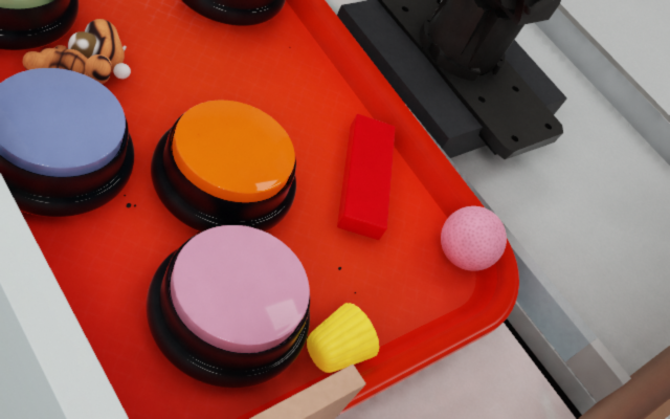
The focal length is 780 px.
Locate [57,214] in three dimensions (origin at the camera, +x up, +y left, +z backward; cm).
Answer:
(-0.2, 14.7, -40.9)

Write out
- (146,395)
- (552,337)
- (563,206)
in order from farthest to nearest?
(563,206) → (552,337) → (146,395)

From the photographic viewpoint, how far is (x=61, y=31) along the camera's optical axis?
1.584 ft

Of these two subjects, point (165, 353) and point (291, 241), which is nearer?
point (165, 353)

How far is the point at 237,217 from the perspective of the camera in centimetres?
43.5

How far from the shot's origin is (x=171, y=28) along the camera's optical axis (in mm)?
530

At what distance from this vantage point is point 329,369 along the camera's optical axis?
1.319 ft

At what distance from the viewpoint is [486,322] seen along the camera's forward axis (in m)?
0.456

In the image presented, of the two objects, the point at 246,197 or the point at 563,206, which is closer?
the point at 246,197

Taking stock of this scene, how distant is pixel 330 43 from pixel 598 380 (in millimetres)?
297

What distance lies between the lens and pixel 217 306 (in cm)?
37.4

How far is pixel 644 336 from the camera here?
0.547 meters

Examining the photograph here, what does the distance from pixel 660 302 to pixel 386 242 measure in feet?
0.762

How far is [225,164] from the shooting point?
1.397 feet

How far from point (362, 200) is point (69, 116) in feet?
0.580

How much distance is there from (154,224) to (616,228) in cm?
36.4

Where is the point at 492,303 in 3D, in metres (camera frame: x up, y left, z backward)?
(-0.057, -0.095, -0.469)
